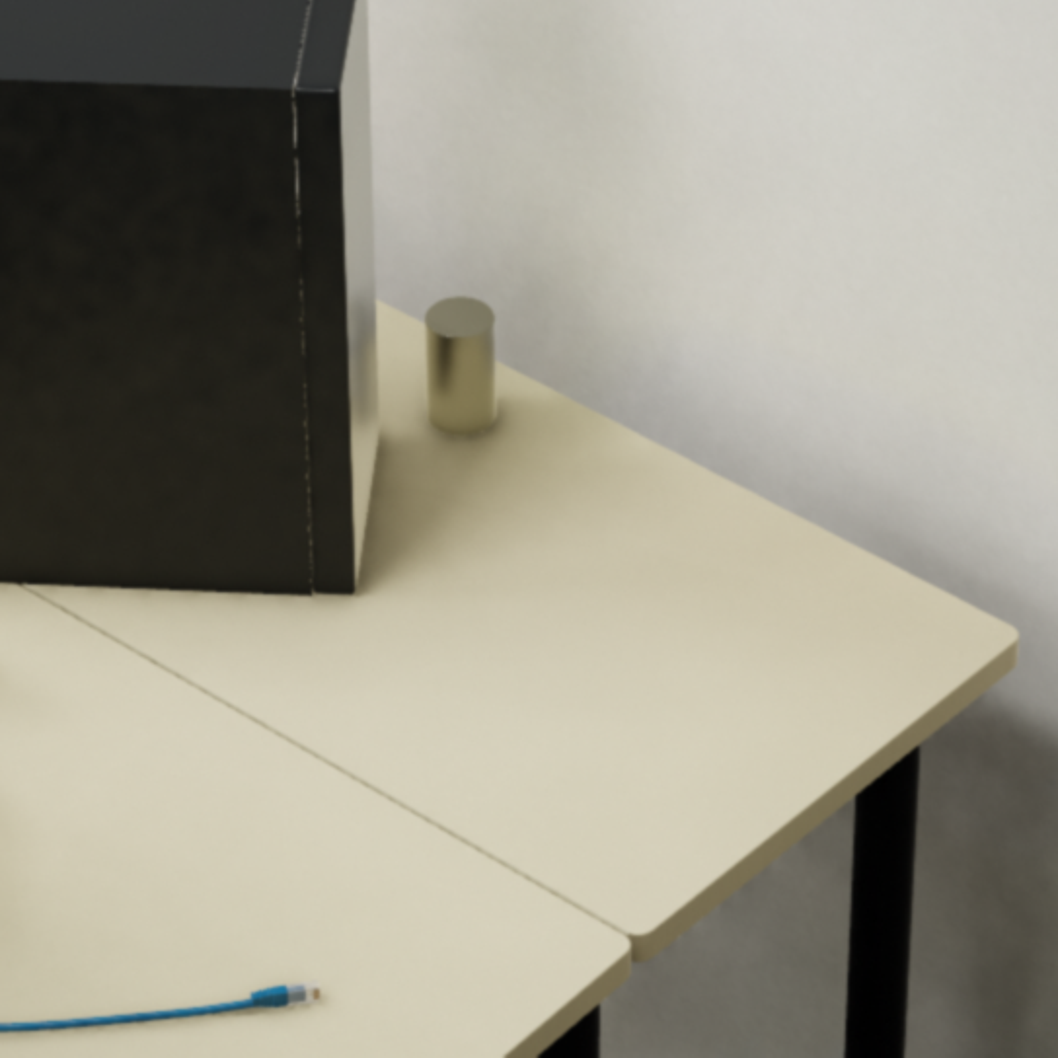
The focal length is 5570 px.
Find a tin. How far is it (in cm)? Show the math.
Pixel: (454, 326)
Edges: (460, 296), (460, 436)
Size in the image = 436 - 296 = 140 px
Real size ~ 10.0 cm
Distance from the camera = focal length * real size / size in the image = 5570 * 10.0 / 140 = 397.9 cm
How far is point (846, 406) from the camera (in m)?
3.93
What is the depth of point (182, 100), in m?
3.57
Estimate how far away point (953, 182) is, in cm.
374.1
